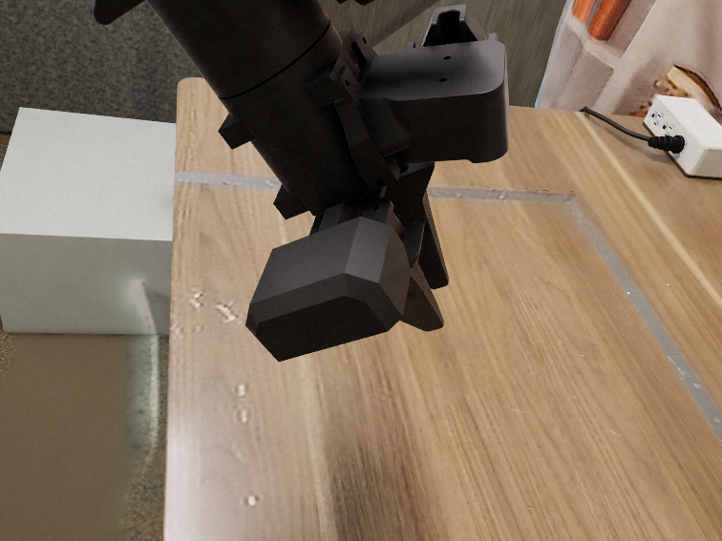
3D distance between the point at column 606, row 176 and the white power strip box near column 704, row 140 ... 14 cm
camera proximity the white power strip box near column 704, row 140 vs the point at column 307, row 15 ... the point at column 307, row 15
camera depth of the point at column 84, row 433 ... 143 cm
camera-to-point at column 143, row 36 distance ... 198 cm
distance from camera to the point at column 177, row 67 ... 208 cm
